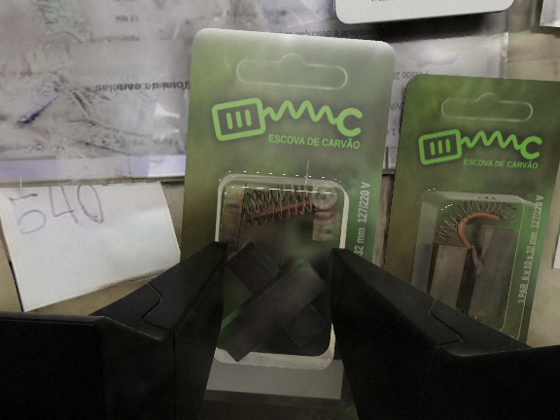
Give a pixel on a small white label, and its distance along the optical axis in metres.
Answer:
(115, 243), 0.142 metres

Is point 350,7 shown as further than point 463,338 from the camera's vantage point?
Yes

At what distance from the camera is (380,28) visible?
0.14m

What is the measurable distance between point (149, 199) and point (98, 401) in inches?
4.42

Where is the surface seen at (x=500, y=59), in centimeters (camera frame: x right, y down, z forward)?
(7.3, -5.0, 14.3)

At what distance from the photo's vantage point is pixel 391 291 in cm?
7.9

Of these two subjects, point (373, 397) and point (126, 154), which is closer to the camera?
point (373, 397)

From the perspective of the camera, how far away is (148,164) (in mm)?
137

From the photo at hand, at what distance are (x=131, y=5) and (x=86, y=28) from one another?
0.68 inches

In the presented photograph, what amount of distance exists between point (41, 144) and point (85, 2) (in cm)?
5.0

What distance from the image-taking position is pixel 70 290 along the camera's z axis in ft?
0.47

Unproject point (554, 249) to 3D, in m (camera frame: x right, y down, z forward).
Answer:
(0.099, 0.014, 0.156)

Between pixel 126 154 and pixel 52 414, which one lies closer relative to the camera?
pixel 52 414

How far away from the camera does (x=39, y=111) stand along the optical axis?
0.434ft

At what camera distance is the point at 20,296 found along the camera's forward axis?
140 mm

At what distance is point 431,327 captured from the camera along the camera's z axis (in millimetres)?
65

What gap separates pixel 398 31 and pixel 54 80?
0.12 m

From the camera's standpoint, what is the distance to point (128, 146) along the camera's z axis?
13.6 centimetres
